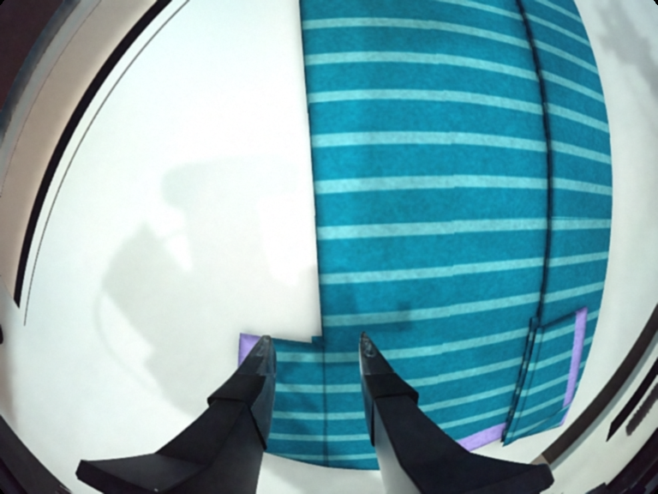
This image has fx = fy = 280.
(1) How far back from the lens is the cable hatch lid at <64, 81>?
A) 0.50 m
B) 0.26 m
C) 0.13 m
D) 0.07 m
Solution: C
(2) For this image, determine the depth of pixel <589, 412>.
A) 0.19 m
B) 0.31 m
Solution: B
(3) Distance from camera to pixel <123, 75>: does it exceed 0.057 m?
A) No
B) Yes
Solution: B
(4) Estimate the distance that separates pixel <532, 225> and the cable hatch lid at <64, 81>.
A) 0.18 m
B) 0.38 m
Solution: B
